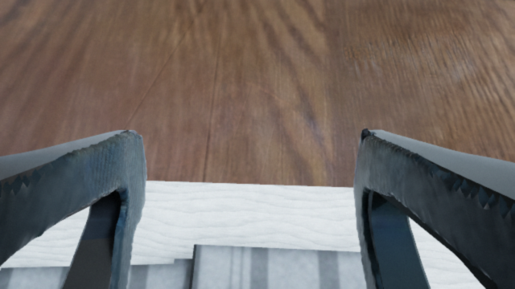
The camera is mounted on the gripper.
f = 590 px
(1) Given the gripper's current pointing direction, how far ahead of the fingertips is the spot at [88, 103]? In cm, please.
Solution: 28.7 centimeters
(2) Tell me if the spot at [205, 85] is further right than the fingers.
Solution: No
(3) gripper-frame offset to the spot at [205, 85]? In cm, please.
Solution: 3.7 centimeters left, 11.4 centimeters down, 31.0 centimeters forward
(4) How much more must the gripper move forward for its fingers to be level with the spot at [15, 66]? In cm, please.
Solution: 32.1 centimeters
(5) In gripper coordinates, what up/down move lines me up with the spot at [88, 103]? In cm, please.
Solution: 11.8 centimeters down
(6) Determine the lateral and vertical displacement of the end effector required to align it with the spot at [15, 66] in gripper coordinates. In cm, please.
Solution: 18.2 centimeters left, 10.3 centimeters down
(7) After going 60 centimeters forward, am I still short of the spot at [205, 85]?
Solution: No
